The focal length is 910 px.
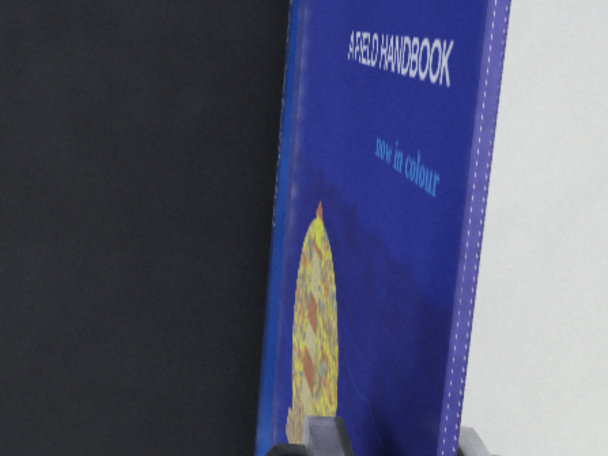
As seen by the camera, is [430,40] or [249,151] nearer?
[430,40]

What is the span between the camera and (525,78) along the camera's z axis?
29.9 cm

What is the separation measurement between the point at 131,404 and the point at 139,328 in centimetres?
3.1

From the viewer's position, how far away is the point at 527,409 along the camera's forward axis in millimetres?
324

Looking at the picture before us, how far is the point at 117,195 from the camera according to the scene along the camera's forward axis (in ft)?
1.09

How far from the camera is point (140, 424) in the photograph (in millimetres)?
353

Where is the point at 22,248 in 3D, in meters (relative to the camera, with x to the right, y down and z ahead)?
(-0.104, 0.008, 0.335)

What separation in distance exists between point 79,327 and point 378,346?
20.4 cm

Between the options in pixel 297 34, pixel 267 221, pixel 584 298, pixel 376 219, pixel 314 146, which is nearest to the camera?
pixel 376 219

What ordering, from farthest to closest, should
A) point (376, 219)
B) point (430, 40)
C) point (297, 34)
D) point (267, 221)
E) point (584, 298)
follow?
point (267, 221)
point (584, 298)
point (297, 34)
point (376, 219)
point (430, 40)

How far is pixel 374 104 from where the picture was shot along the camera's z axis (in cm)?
17.6

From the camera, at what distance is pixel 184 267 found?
341mm

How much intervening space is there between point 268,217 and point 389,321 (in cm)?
18.6

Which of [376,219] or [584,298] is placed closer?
[376,219]

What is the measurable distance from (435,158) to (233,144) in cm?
20.6

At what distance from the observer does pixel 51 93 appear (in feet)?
1.06

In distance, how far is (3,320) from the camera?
34.0 cm

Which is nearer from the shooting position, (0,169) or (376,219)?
(376,219)

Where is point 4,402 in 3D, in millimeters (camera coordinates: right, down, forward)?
(-114, 67, 346)

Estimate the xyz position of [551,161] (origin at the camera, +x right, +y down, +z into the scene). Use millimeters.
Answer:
(82, -22, 306)

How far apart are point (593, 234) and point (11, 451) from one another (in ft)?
0.76

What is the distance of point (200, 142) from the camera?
1.090 feet

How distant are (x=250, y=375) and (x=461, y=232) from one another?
242mm
